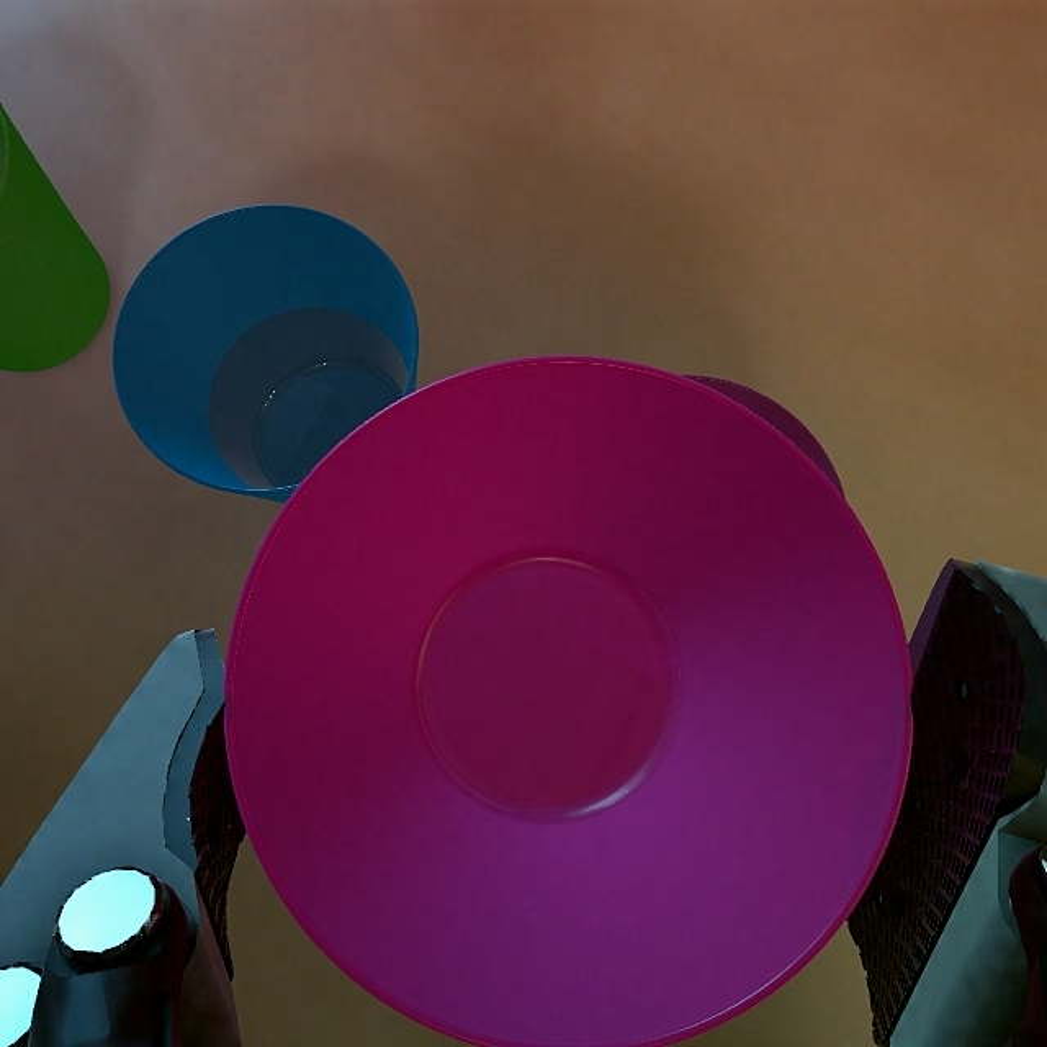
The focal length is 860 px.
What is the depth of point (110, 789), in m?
0.09
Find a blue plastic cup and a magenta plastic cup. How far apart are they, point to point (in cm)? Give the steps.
Blue plastic cup: at (208, 313), depth ≈ 25.5 cm
Magenta plastic cup: at (550, 570), depth ≈ 18.4 cm
Difference across the image ≈ 12.3 cm
Depth difference = 25.5 - 18.4 = 7.1 cm
Distance = √(difference across the image² + depth difference²) = √(12.3² + 7.1²) = 14.2 cm
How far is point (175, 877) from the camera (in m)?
0.08
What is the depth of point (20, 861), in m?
0.08
